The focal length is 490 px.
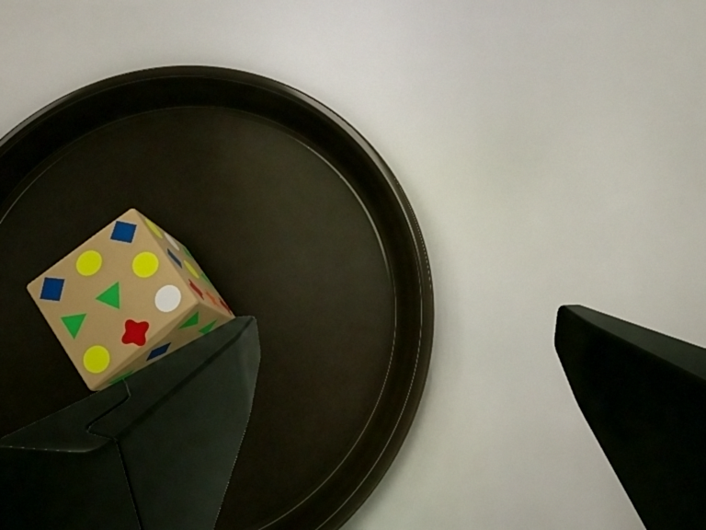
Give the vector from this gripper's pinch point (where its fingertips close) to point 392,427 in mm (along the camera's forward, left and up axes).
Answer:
(120, -7, -61)

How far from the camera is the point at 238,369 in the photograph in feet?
0.301

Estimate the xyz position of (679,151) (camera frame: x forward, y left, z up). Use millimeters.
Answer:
(270, -182, 63)

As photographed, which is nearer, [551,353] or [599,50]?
[551,353]

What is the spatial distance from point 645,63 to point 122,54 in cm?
31.2

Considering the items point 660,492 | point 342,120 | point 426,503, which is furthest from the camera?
point 342,120

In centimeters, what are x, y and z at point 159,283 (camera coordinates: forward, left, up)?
(20.3, 8.1, -0.8)

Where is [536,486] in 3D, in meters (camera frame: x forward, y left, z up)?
(0.237, -0.089, -0.108)

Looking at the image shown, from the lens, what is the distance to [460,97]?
0.282m

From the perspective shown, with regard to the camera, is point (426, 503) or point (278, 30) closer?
point (426, 503)

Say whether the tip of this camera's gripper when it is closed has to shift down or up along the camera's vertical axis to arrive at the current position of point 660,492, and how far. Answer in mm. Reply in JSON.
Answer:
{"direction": "down", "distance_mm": 20}

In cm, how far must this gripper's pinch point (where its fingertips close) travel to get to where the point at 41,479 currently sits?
7.5

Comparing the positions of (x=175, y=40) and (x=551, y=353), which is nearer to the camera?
(x=551, y=353)

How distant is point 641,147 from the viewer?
271 millimetres

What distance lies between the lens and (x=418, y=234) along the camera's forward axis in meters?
0.246

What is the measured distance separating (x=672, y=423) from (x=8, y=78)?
369 millimetres

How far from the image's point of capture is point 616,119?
0.276 meters

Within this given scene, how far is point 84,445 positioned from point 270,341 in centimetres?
20.0

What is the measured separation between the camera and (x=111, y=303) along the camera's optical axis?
202 mm

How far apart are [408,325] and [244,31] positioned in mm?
204

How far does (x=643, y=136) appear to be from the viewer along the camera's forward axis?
273 millimetres

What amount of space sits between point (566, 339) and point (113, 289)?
0.178 metres

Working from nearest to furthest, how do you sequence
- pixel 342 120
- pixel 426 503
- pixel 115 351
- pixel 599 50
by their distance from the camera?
pixel 115 351
pixel 426 503
pixel 342 120
pixel 599 50

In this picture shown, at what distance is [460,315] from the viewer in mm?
256

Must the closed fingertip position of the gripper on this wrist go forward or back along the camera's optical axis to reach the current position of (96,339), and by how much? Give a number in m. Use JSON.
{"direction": "forward", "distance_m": 0.092}

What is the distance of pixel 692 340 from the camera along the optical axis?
248 mm

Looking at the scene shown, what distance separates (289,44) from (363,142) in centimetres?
8.9
